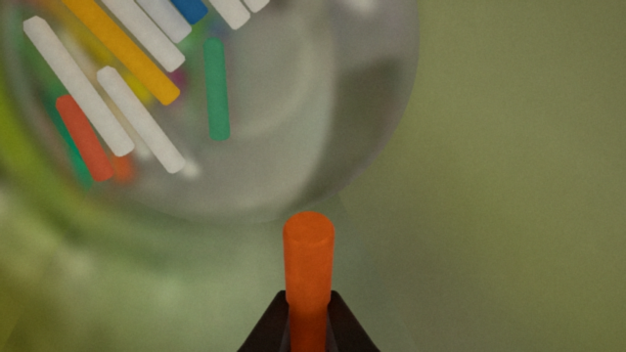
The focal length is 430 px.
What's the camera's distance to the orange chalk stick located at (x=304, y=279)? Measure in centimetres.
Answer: about 9.3 centimetres
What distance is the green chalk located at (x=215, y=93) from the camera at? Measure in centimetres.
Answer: about 18.6 centimetres
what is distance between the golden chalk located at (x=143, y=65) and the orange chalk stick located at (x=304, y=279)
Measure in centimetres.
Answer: about 12.7 centimetres
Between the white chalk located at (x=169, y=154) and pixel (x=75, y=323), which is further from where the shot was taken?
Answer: the white chalk located at (x=169, y=154)
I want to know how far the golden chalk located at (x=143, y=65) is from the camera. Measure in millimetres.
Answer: about 176 millimetres
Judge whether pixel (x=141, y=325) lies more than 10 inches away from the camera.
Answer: no
